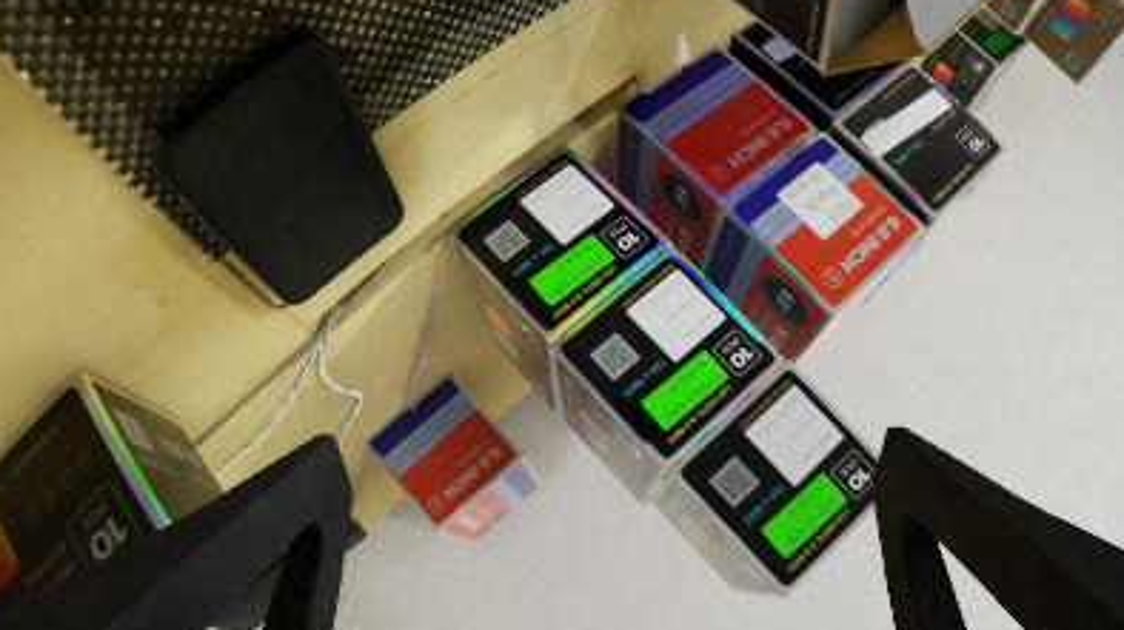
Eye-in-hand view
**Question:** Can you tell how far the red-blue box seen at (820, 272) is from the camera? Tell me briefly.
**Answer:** The z-distance from the camera to the red-blue box seen at (820, 272) is 42.8 centimeters.

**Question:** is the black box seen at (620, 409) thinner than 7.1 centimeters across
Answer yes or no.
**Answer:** No

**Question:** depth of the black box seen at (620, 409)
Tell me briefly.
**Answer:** The estimated depth of the black box seen at (620, 409) from the camera is 40.7 centimeters.

